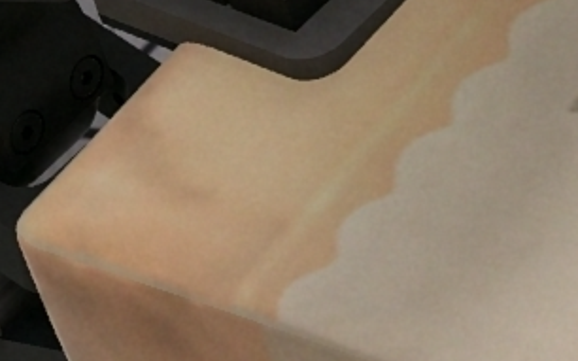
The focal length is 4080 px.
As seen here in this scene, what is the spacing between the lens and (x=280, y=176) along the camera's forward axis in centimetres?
46.5

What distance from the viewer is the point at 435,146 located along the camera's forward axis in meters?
0.46

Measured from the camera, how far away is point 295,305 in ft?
1.48

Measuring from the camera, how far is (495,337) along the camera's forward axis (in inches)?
17.23

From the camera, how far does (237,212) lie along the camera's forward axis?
0.46 metres

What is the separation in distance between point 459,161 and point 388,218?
0.01 m

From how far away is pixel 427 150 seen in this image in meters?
0.46

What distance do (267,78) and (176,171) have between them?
16 mm

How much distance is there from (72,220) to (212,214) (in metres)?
0.02

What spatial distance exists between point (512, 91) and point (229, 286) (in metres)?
0.04

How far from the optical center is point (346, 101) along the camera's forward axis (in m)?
0.47

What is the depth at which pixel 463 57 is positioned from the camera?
1.543 ft

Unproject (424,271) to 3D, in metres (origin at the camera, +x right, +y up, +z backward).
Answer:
(0.015, -0.010, -0.448)

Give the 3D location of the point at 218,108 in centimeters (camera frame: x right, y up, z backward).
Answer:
(-0.8, 0.8, -47.6)

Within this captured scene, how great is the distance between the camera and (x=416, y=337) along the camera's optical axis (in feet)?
1.45

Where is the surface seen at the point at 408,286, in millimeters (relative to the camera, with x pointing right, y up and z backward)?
(13, -12, -447)
